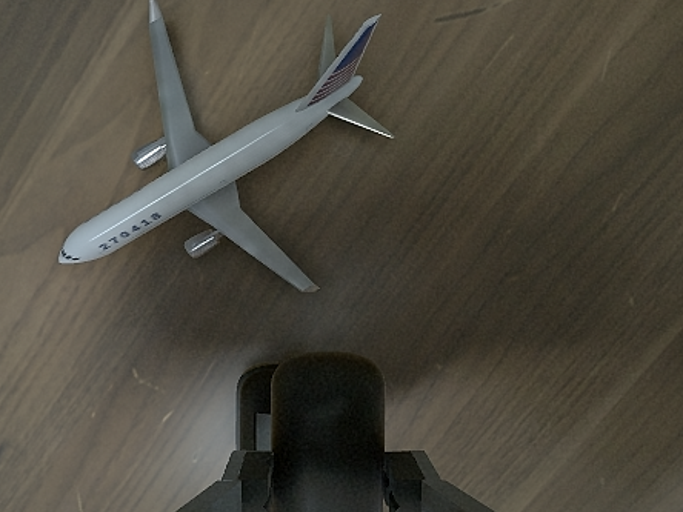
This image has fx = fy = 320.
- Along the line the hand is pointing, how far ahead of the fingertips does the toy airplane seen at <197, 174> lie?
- about 1.3 cm
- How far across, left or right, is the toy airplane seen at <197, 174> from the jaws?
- 4.9 cm left
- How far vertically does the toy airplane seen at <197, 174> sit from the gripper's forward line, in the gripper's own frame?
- 10.8 cm up
